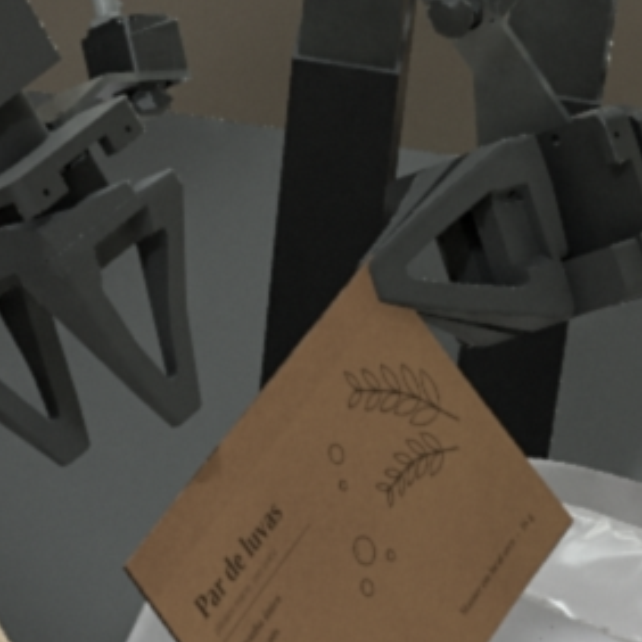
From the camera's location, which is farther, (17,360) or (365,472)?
(17,360)

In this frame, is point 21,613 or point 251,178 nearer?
point 21,613

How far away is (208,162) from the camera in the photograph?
9.903 ft

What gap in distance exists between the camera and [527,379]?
267.2cm

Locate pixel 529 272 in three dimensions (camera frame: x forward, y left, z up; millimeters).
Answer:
(1959, -74, 17)

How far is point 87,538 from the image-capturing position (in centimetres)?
280.8

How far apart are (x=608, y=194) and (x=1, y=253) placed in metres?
0.281

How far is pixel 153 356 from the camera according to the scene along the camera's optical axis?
9.537ft

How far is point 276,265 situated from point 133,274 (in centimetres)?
31.6

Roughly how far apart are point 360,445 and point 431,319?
0.069m

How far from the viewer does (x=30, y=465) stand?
2.842 m

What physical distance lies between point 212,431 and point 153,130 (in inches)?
9.14

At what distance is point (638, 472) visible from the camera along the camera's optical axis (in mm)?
2873

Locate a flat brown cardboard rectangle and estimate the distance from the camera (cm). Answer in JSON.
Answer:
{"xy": [415, 483], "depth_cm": 192.2}

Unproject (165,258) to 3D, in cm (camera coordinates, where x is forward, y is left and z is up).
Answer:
(181.2, 5.1, 2.0)

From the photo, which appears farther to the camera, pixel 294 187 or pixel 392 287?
pixel 294 187

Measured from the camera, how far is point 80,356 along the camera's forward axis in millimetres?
2903

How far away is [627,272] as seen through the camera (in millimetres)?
1953
